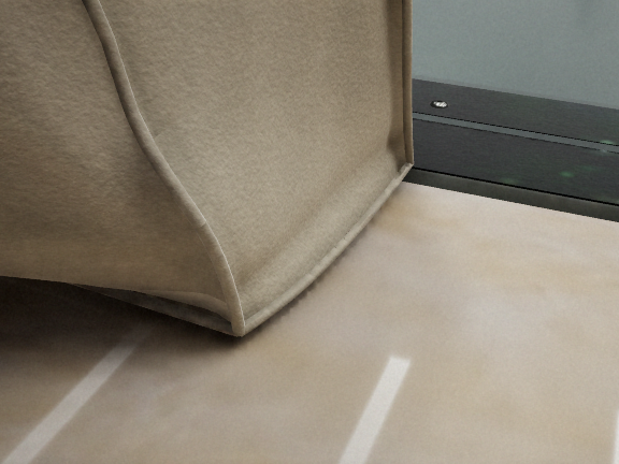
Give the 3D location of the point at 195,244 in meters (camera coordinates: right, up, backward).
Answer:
(-0.034, -0.004, -0.273)

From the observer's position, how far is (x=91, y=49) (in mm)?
243

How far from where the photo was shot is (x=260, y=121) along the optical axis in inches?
11.67

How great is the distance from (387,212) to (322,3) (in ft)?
0.34

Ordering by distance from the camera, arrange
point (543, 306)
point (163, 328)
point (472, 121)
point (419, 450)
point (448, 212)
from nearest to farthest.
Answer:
point (419, 450) → point (163, 328) → point (543, 306) → point (448, 212) → point (472, 121)

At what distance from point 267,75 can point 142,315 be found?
9.0 centimetres

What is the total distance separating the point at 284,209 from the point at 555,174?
161 millimetres

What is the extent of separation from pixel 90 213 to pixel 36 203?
1.5 cm

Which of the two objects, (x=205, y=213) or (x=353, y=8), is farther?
(x=353, y=8)

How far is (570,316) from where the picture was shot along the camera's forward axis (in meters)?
0.32

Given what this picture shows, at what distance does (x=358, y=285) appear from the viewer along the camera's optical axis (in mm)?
334

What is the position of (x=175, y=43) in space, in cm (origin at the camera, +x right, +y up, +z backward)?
(-3.8, 5.3, -26.2)

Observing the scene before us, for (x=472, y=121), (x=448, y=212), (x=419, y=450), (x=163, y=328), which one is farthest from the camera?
(x=472, y=121)

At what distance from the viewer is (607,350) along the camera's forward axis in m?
0.30

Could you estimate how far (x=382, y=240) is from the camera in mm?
365

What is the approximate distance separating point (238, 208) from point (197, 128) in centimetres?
2.9

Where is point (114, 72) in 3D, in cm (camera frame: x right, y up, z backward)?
(-5.2, 4.3, -24.9)

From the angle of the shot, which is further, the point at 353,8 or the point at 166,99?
the point at 353,8

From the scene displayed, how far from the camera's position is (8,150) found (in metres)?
0.24

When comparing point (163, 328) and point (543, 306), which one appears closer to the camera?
point (163, 328)

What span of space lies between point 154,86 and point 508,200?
202mm

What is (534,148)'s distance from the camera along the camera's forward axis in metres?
0.45

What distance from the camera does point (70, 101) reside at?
244mm
